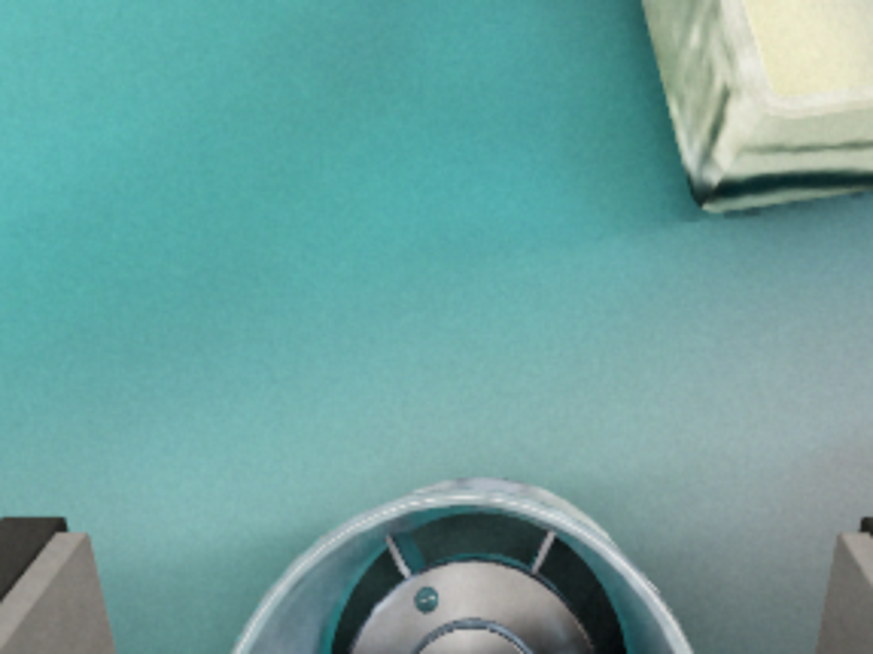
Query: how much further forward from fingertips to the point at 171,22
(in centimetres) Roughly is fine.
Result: Approximately 11 cm
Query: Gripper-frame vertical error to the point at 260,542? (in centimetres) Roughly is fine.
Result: 3 cm down
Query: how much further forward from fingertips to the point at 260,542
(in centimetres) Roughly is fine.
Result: Approximately 4 cm
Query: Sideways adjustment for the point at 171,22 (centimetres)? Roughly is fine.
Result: 7 cm to the left
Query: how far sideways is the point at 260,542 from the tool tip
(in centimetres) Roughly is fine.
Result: 4 cm to the left
